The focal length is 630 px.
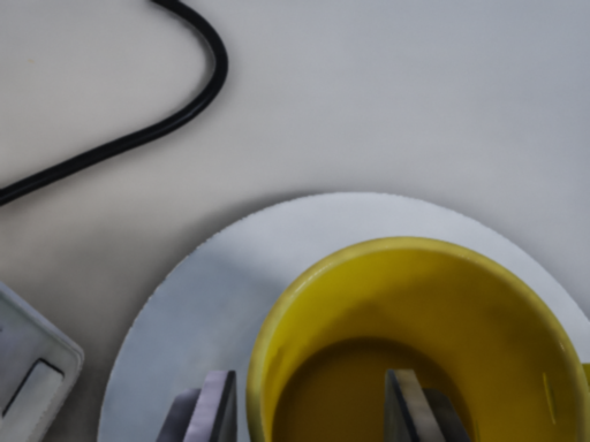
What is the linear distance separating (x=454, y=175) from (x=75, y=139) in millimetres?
176

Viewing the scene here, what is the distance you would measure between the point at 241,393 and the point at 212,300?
3.7cm

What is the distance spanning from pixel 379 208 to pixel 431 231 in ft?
0.076

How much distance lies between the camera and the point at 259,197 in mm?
281

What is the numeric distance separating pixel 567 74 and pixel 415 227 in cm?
12.8

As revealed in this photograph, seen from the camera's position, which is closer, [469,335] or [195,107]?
[469,335]

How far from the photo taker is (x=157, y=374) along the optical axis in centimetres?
23.1

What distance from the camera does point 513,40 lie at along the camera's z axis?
322mm

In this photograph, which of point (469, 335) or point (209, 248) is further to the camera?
point (209, 248)

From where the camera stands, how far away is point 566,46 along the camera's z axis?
0.320m

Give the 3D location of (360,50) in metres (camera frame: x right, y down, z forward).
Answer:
(0.033, -0.087, 0.318)

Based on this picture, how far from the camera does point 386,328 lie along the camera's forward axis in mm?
227

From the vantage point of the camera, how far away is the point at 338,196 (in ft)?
0.851

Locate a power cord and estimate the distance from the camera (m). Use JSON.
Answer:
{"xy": [194, 112], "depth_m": 0.293}

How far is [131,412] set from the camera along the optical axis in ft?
0.734

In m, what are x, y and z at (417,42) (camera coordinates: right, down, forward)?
(0.063, -0.092, 0.321)

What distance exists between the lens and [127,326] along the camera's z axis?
25.5 cm

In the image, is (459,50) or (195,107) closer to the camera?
(195,107)
